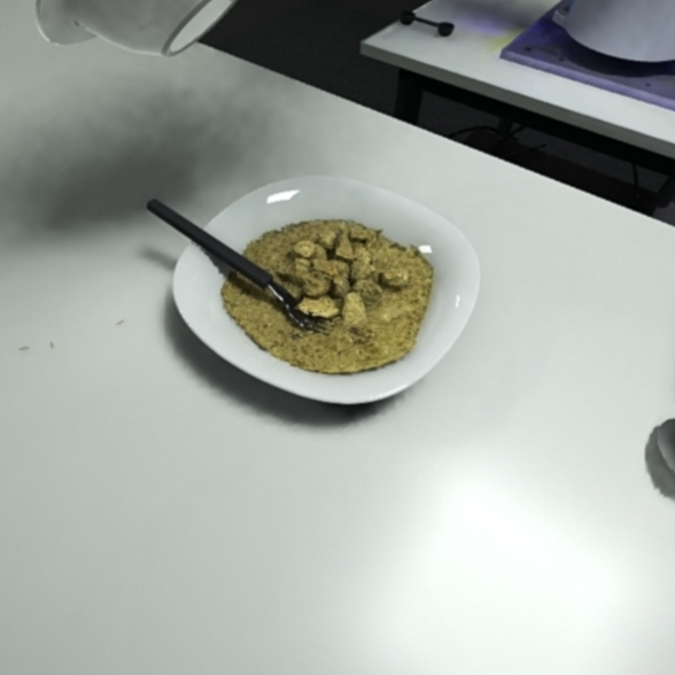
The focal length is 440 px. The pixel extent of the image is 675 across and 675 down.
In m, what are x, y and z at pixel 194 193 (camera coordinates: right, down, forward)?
(-0.142, -0.143, 0.435)

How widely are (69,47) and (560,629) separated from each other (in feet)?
2.76

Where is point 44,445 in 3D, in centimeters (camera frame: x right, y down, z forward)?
(-18.6, 6.9, 28.1)

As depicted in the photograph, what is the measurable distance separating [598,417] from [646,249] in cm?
20.2

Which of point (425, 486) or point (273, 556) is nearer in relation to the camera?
point (273, 556)

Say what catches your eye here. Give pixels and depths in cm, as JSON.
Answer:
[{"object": "black handled fork", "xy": [224, 254], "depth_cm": 32.8}, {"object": "white oval bowl", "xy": [400, 219], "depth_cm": 37.2}]

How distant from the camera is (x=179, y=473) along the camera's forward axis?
27.4 cm

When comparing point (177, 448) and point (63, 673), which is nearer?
point (63, 673)

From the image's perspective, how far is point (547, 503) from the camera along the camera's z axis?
0.888 ft

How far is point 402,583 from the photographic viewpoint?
24.3 cm

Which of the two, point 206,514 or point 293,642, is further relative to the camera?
point 206,514

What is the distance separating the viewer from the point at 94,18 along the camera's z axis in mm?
246

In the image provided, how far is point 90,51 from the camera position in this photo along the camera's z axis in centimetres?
61.2

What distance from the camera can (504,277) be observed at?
1.251 ft

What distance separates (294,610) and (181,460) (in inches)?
4.30

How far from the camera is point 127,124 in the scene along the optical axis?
50.4 cm

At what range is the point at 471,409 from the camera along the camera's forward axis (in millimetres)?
306

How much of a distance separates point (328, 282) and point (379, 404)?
99 mm
